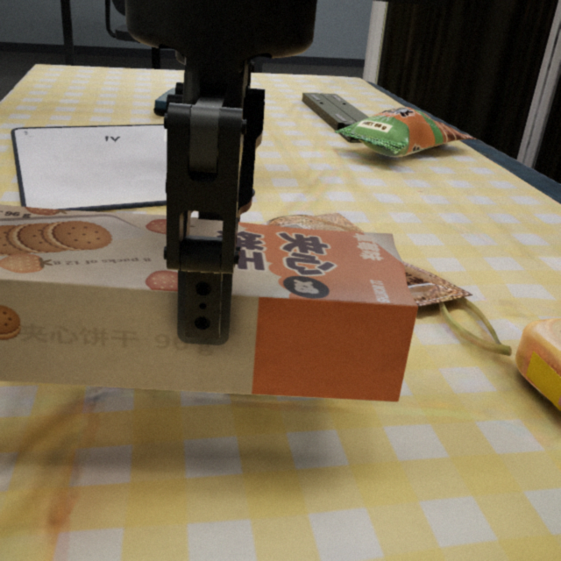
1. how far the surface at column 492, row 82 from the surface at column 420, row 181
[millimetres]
865 millimeters
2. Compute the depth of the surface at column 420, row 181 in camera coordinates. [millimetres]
757 millimeters
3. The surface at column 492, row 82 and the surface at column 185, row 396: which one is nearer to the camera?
the surface at column 185, row 396
